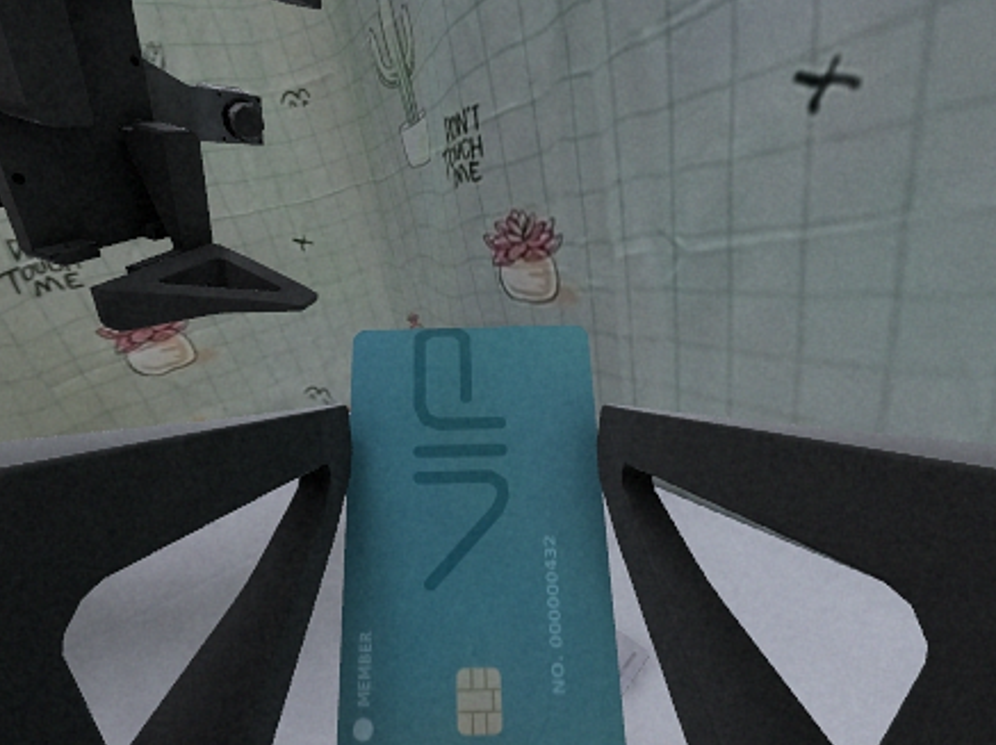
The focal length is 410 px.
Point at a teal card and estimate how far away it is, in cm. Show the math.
Pixel: (488, 613)
Endpoints: (344, 550), (608, 544)
Apparent size = sqrt((608 - 344)^2 + (550 - 544)^2) = 264 px
Actual size ≈ 5.5 cm
Depth = focal length * actual size / apparent size = 410 * 5.5 / 264 = 8.5 cm
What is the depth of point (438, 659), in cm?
8.1
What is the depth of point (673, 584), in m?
0.063
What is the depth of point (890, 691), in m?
0.179
